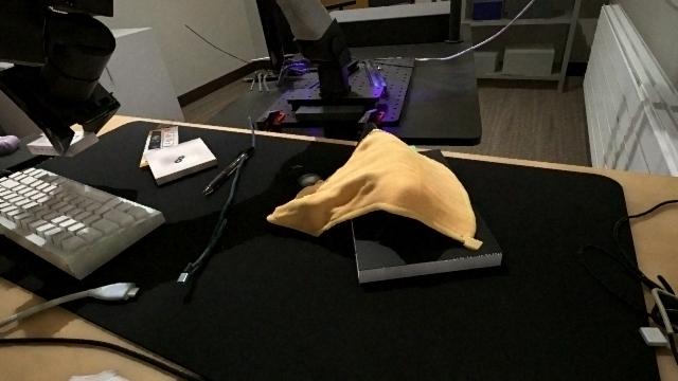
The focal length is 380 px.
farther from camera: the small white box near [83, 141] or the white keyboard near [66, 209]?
The small white box

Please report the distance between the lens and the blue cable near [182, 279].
367 mm

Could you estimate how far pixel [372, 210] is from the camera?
379 mm

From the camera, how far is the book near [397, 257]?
361 mm

